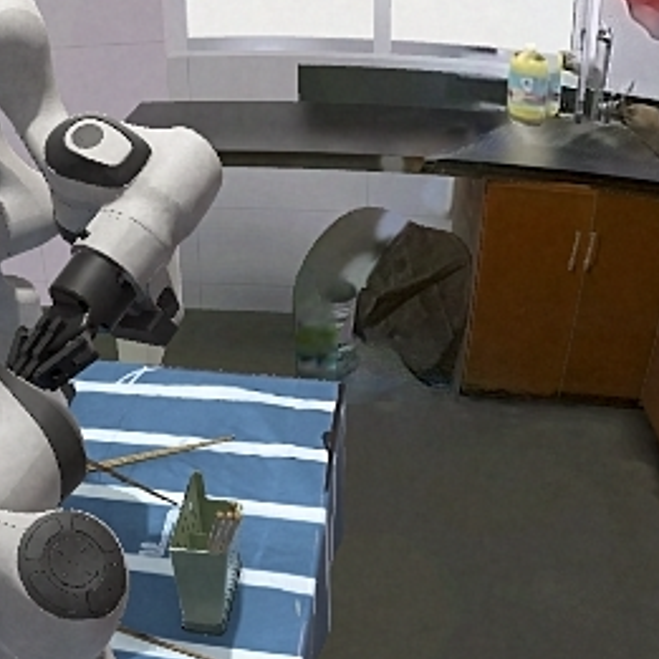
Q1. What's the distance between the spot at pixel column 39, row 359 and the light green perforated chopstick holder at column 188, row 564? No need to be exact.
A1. ~31 cm.

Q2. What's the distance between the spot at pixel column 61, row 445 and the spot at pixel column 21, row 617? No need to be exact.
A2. ~14 cm.

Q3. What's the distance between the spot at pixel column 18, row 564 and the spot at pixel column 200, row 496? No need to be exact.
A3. ~58 cm.

